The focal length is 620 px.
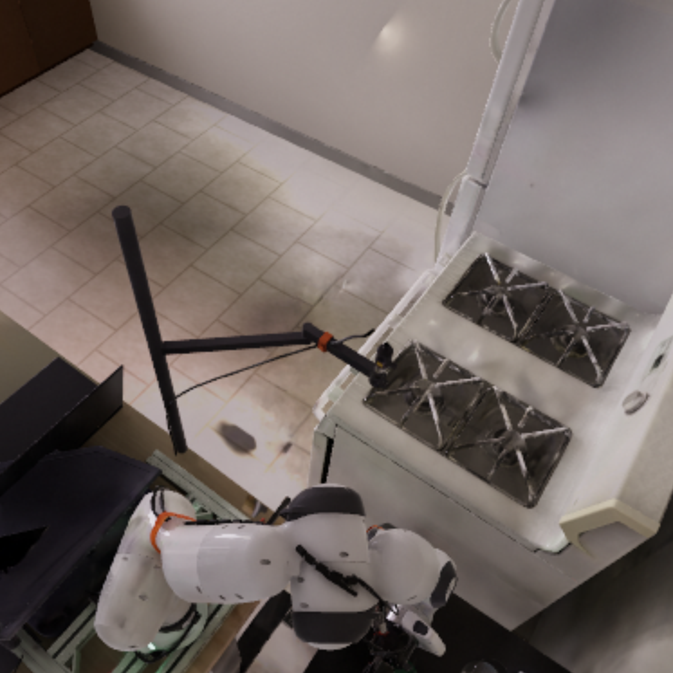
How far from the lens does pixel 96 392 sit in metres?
1.33

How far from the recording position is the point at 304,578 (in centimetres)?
81.1

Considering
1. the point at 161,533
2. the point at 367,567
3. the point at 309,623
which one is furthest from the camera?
the point at 161,533

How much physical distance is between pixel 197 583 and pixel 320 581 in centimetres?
17.3

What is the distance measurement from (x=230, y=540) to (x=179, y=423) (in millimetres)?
633

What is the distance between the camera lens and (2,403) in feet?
5.05

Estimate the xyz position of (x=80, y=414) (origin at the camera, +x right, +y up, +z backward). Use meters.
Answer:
(-0.577, -0.185, -1.336)

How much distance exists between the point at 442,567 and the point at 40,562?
795 millimetres

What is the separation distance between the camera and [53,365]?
1623mm

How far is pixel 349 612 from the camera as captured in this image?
0.80 m

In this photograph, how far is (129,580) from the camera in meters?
0.91

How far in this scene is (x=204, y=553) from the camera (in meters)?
0.83

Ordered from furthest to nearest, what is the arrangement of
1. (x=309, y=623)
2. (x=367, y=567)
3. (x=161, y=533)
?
(x=161, y=533) → (x=367, y=567) → (x=309, y=623)

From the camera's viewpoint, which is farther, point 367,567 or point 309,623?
point 367,567

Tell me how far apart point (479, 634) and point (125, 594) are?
0.79 meters

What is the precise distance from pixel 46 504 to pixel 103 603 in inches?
17.75

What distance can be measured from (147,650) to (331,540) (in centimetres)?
63.3

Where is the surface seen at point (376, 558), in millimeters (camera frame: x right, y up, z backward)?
(51, -317, -855)

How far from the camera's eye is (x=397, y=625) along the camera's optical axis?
1.17 meters

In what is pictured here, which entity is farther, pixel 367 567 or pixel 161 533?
pixel 161 533

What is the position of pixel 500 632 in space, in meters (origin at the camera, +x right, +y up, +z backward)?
(0.345, -0.644, -1.326)

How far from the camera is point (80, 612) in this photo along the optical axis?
1.25 metres
